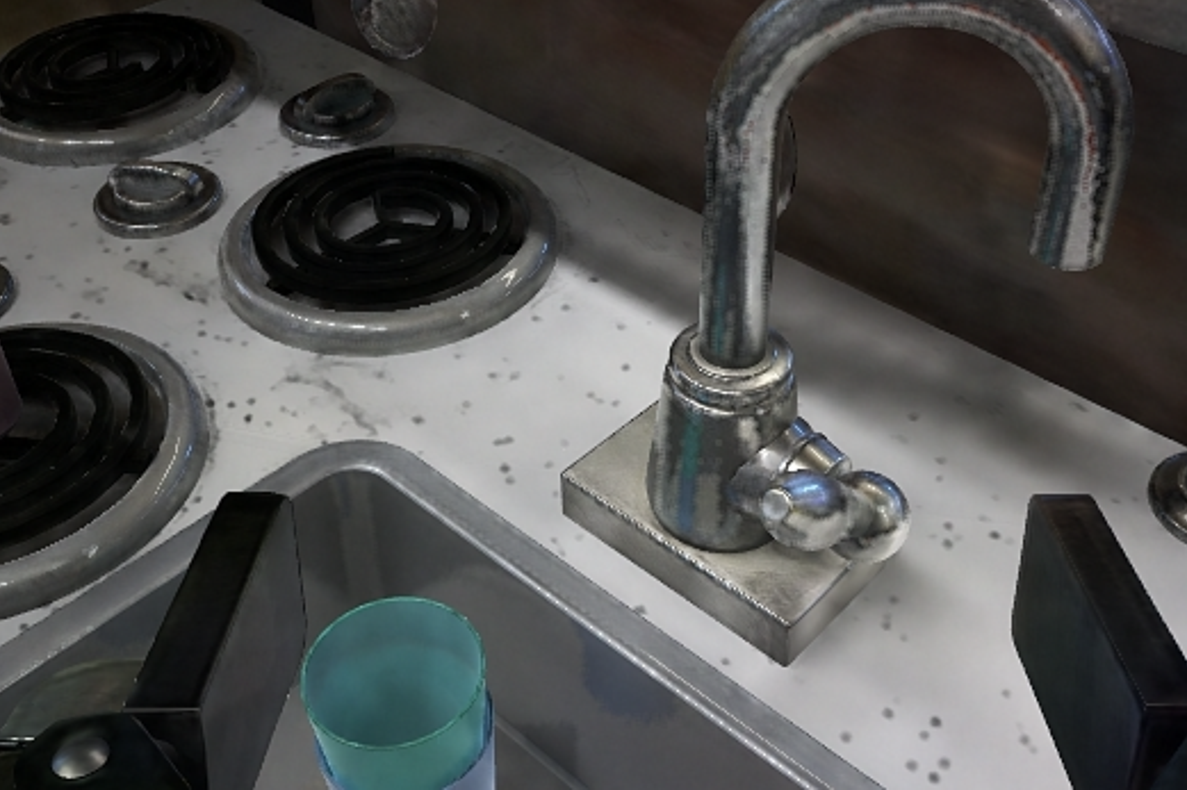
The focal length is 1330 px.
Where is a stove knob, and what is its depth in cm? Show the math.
Location: (347, 108)
Endpoints: (296, 115), (375, 89)
Size in pixels = √((375 - 296)² + (115 - 89)²) = 83 px
True size ≈ 3.9 cm
Distance = focal length × true size / size in pixels = 1330 × 3.9 / 83 = 62.5 cm
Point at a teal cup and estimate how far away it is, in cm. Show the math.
Location: (374, 697)
Endpoints: (300, 693), (485, 693)
Size in pixels = 485 - 300 = 185 px
True size ≈ 4.8 cm
Distance = focal length × true size / size in pixels = 1330 × 4.8 / 185 = 34.5 cm
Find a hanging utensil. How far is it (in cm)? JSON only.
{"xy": [388, 17], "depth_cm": 54.3}
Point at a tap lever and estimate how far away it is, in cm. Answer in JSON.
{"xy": [809, 511], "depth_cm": 31.0}
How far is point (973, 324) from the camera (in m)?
0.483
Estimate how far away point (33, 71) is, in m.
0.625
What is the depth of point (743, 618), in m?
0.376
